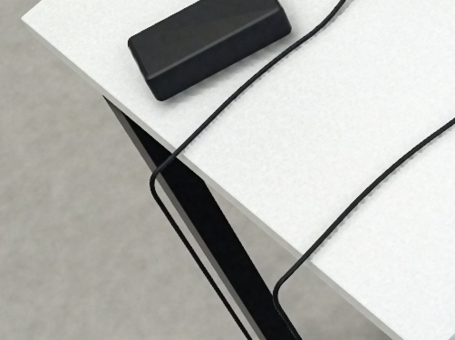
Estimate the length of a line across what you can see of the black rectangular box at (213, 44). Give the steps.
True size ≈ 6.3 cm
Opposite edges: (192, 3), (226, 67)
Size in the image = √((226 - 192)² + (67 - 3)²) = 72 px
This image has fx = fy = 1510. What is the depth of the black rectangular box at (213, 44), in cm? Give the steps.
Depth = focal length · true size / size in the image = 1510 · 6.3 / 72 = 132.1 cm
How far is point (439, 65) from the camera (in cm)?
120.7
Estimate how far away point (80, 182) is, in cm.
211.5
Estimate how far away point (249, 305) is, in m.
1.743
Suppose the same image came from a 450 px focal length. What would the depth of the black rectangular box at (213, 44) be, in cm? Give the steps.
Depth = focal length · true size / size in the image = 450 · 6.3 / 72 = 39.4 cm
